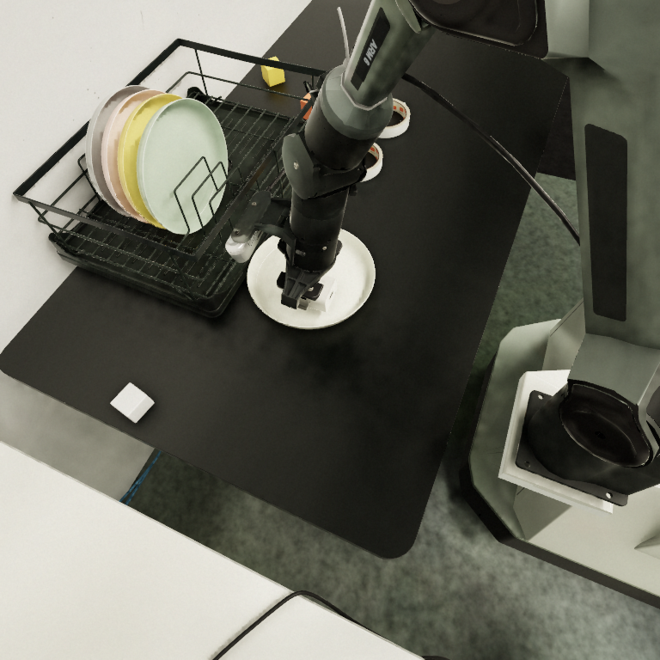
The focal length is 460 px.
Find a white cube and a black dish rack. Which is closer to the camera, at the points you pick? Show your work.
White cube: at (131, 408), depth ≈ 56.0 cm
Black dish rack: at (267, 159), depth ≈ 62.8 cm
Depths: 56.0 < 62.8
Answer: white cube
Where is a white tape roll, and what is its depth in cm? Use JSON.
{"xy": [397, 128], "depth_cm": 81.6}
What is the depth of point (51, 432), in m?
0.841
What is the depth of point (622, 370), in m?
0.272
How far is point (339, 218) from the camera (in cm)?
47.8
